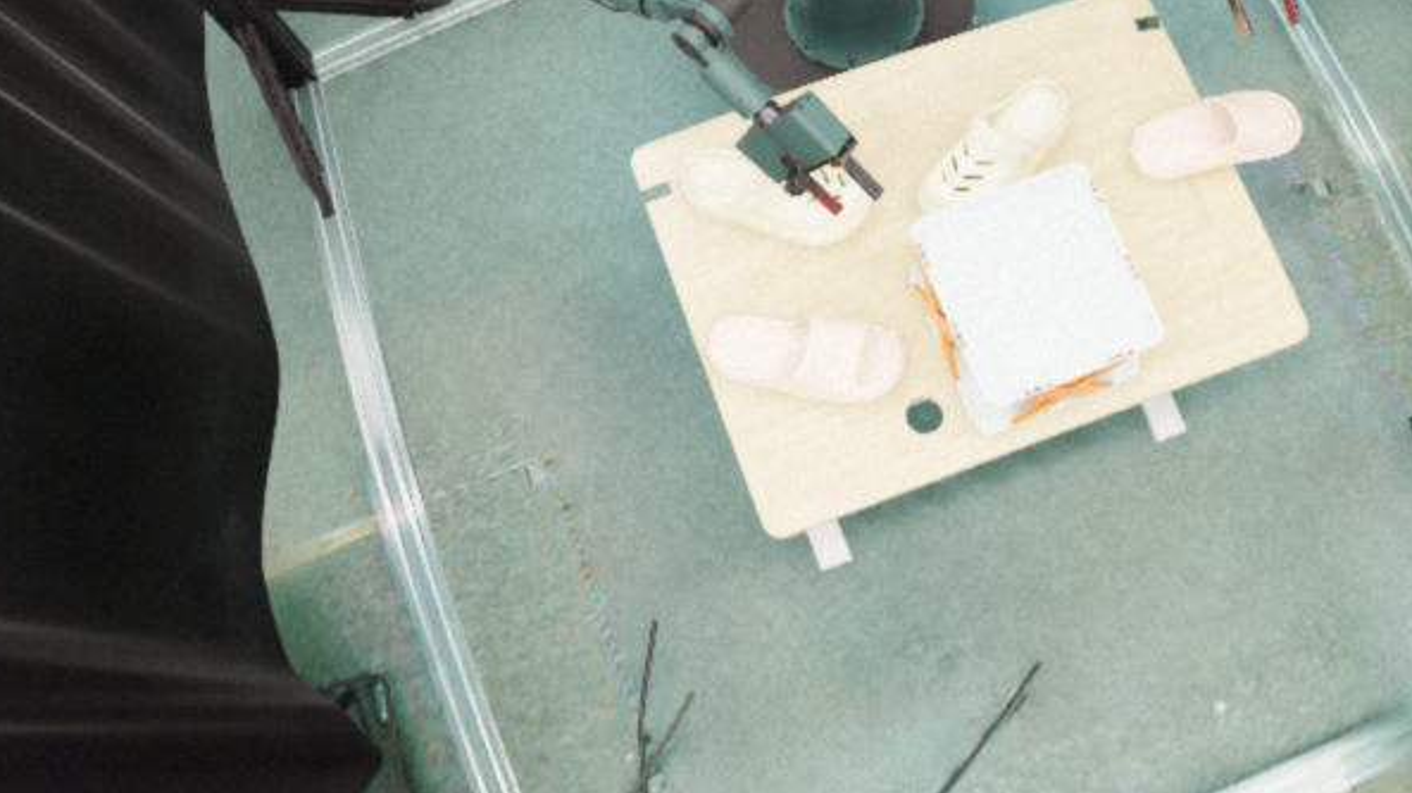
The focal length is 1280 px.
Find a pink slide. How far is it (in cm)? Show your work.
Position in the image: (796, 367)
Opposite edges: (707, 346), (902, 367)
Apparent size = √((902 − 707)² + (367 − 346)²) = 196 px
Physical size ≈ 26.1 cm
Distance = focal length × physical size / apparent size = 1280 × 26.1 / 196 = 170.4 cm
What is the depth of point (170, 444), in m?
1.950
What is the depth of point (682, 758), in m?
2.261
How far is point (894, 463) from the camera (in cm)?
168.9
